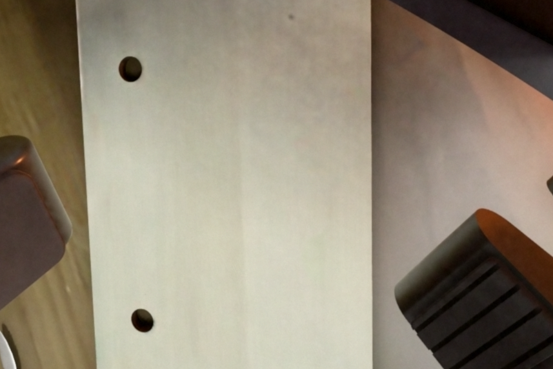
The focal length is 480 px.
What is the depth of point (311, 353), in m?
0.163
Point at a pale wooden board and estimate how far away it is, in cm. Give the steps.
Pixel: (277, 273)
Edge pixels: (87, 200), (371, 199)
Apparent size = √((371 − 87)² + (200 − 199)²) = 284 px
Real size ≈ 10.3 cm
Distance from the camera = focal length × real size / apparent size = 480 × 10.3 / 284 = 17.4 cm
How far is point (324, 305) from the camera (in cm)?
16.0
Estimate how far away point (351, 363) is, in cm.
16.0
